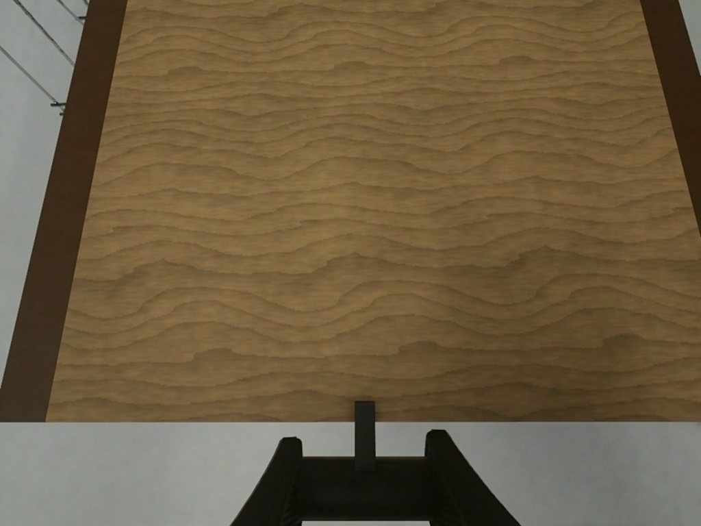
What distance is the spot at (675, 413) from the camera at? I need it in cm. 11.2 cm
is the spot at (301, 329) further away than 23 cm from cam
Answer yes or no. no
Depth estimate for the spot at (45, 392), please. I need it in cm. 11.4 cm
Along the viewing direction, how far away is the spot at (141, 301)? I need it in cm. 12.1 cm
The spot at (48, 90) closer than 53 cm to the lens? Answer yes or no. yes
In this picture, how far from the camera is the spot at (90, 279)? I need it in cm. 12.3 cm
